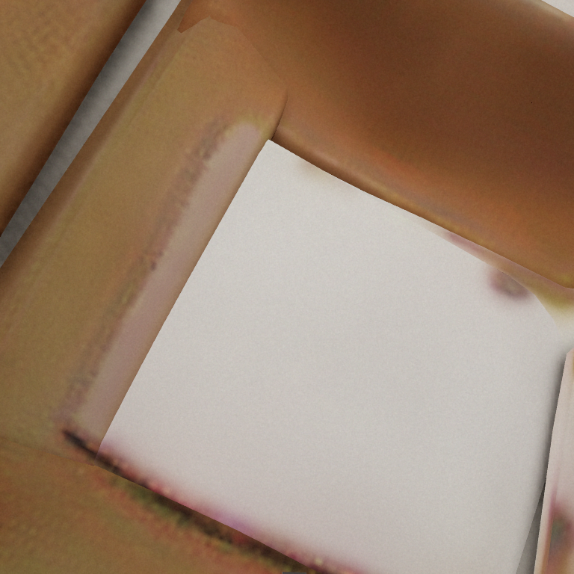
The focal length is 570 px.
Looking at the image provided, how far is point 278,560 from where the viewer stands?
0.279m

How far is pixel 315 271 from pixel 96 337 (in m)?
0.124

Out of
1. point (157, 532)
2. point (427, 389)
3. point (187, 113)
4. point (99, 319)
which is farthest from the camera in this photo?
point (187, 113)

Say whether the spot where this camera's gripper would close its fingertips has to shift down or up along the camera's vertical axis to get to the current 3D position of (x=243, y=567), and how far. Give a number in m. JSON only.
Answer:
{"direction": "down", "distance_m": 0.030}

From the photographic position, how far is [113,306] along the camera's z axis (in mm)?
298

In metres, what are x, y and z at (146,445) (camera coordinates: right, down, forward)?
(-0.070, 0.079, 0.285)

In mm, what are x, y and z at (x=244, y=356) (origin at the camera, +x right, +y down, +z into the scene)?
(-23, 37, 305)

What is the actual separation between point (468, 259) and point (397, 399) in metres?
0.098

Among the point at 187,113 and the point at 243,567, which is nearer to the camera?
the point at 243,567

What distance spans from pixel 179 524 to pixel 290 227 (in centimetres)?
16.9

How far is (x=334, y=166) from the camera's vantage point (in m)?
0.356

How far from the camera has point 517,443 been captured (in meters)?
0.315

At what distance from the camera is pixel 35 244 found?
30.6cm

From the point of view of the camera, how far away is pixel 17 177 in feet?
0.922

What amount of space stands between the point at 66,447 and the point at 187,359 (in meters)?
0.071

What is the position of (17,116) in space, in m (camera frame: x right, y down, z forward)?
(-0.132, -0.083, 0.279)

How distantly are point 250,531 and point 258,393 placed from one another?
6.7cm

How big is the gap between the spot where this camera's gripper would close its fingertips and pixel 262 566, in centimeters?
10.8

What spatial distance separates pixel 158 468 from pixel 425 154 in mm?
241

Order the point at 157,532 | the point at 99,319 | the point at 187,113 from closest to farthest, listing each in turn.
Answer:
the point at 157,532, the point at 99,319, the point at 187,113

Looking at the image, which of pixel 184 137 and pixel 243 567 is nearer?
pixel 243 567

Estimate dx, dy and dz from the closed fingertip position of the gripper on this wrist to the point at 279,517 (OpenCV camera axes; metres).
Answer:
(-0.043, 0.011, 0.099)

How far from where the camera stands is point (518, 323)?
1.104 feet

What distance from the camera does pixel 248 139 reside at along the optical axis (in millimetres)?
344

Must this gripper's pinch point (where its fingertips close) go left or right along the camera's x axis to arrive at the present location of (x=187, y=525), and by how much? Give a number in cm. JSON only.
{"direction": "left", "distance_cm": 8.7}

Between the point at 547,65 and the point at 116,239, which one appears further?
the point at 547,65

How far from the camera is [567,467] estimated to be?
301 mm
